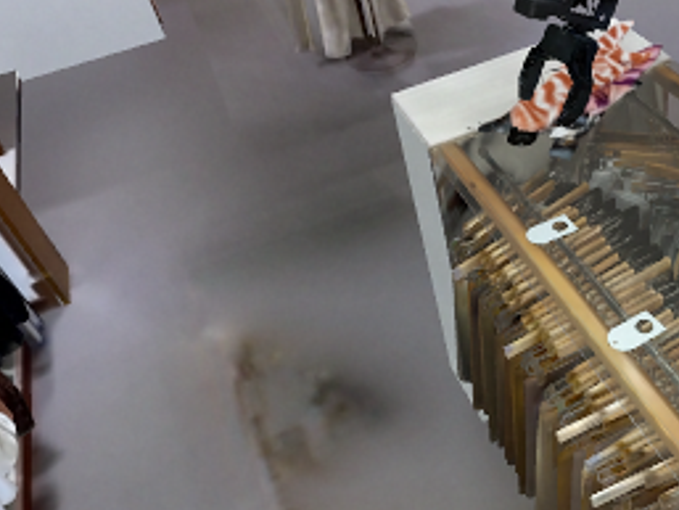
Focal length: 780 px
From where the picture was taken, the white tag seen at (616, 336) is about 1.14 m away.
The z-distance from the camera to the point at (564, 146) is 1.51 m.
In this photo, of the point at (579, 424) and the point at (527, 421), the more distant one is the point at (527, 421).
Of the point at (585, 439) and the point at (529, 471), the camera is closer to the point at (585, 439).
